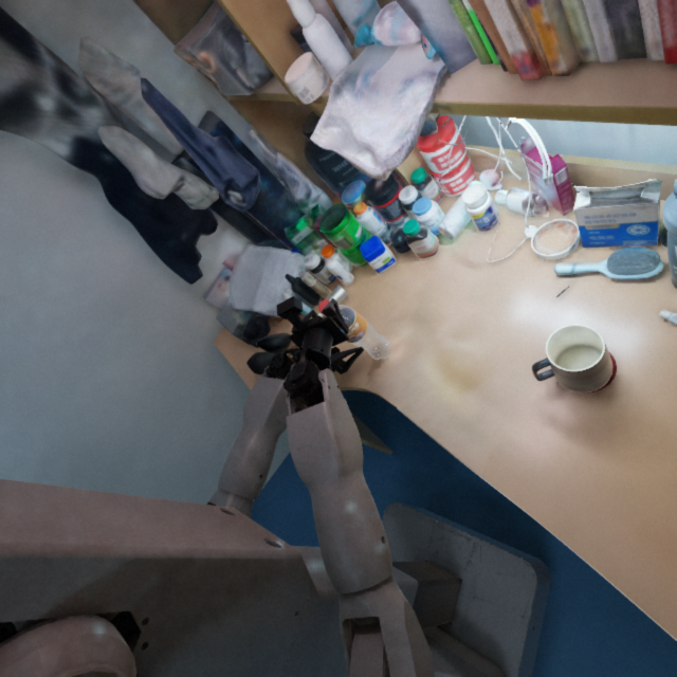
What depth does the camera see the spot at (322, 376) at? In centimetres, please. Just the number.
67.7

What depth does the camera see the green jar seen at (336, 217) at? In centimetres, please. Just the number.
108.9

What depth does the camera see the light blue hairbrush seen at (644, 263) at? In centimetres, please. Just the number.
72.5

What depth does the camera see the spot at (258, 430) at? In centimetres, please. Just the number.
92.7

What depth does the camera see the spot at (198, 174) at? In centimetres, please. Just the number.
118.6

